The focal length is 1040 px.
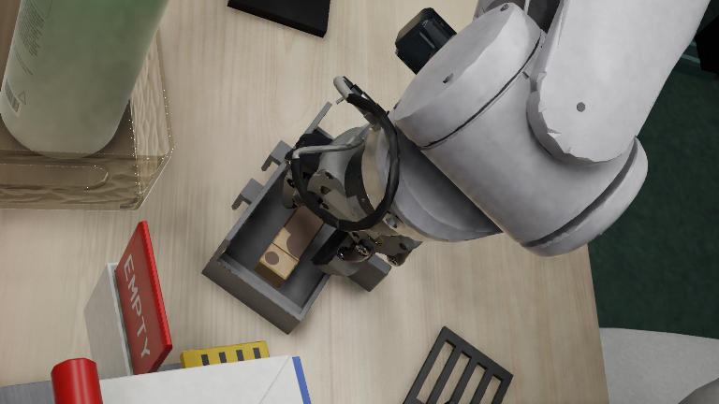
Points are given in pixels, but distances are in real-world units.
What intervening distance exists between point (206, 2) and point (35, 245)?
0.812ft

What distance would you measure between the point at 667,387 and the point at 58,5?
2.828 ft

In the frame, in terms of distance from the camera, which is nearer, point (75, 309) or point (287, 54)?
point (75, 309)

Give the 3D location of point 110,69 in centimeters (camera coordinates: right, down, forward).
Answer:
(-14.3, -7.6, 60.0)

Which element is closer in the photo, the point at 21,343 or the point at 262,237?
the point at 21,343

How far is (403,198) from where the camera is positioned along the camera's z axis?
51.5 cm

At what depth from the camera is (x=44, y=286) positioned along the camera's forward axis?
64.0 centimetres

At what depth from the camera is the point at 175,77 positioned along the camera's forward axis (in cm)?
75.3

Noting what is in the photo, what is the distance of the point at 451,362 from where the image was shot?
730mm

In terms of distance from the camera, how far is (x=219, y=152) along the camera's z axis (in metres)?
0.74

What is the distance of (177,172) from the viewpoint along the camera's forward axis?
71.6 cm

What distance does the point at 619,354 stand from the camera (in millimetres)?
1187

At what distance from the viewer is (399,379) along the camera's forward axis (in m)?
0.71

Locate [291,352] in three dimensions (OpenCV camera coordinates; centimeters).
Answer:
(-4.5, 9.9, 68.8)

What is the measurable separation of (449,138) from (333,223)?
0.299 ft

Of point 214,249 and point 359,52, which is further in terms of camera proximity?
point 359,52

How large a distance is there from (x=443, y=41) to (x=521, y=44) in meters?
0.19

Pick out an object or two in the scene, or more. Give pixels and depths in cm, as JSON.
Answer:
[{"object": "spotted rectangular block", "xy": [275, 267], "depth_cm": 68.8}, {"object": "sign", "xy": [137, 264], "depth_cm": 46.6}]
